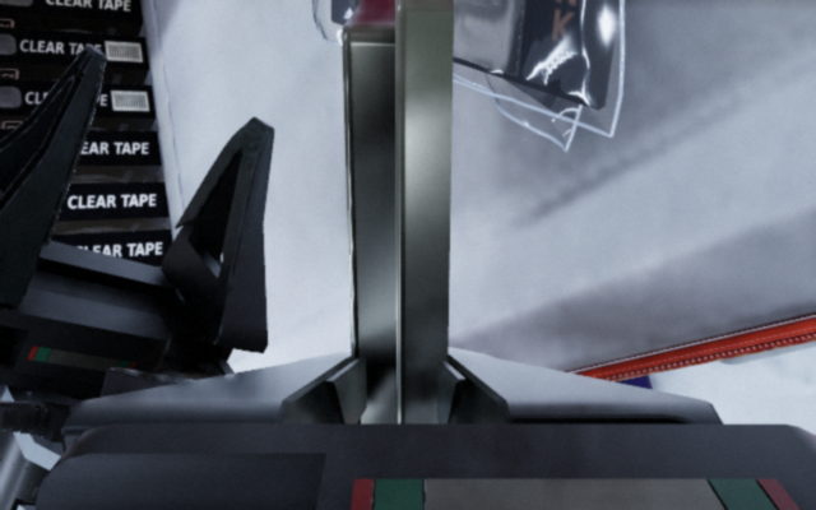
left or right of the gripper, pixel (x=55, y=102)? -> left
How far do the fingertips need to slide left or right to match up with pixel (x=633, y=188)? -> 6.0 centimeters right
Pixel (x=798, y=138) — how much sideways and how much up or down to line up? -> 8.3 centimeters right; 4.4 centimeters up
